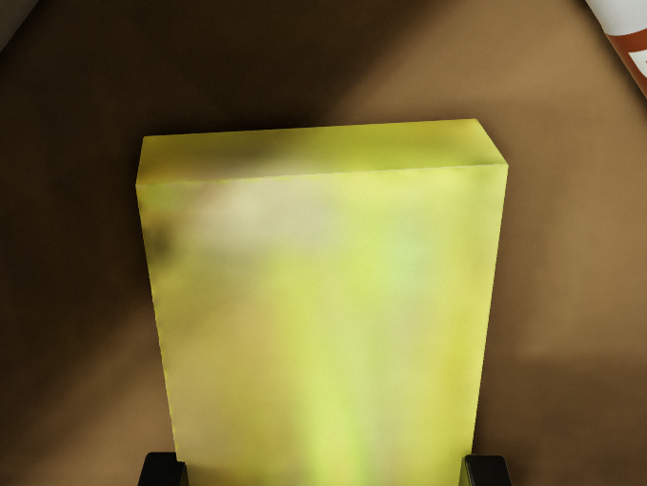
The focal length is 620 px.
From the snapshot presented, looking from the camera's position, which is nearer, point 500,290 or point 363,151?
point 363,151

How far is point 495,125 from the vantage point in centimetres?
10.6

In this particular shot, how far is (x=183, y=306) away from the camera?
0.091 metres

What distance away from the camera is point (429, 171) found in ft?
0.275

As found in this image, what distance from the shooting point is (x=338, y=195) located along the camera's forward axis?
8.5 centimetres

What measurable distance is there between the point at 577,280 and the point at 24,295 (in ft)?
0.350

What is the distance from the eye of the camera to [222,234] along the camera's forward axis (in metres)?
0.086

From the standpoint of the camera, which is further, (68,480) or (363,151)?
(68,480)

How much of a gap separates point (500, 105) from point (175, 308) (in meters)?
0.063

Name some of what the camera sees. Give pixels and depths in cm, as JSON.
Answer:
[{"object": "yellow block", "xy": [282, 340], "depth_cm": 9.5}]

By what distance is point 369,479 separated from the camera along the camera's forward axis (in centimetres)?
10.9

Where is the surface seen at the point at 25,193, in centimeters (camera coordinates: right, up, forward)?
(-5.1, 0.8, 10.6)

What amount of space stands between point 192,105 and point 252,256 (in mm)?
30

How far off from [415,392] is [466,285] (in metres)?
0.021

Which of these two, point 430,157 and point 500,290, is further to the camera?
point 500,290

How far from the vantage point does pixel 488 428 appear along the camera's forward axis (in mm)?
139

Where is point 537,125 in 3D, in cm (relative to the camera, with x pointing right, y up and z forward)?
(3.7, 2.0, 10.7)

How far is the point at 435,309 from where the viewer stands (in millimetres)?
94
